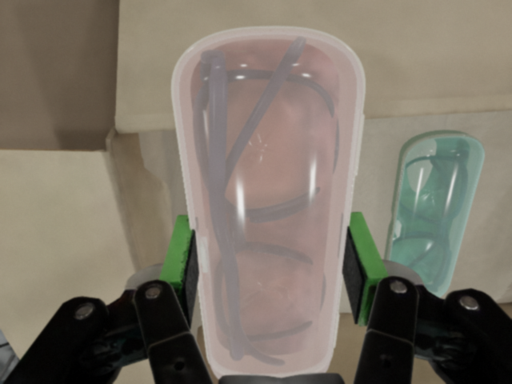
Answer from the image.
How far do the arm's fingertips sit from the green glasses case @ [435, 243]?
About 0.204 m
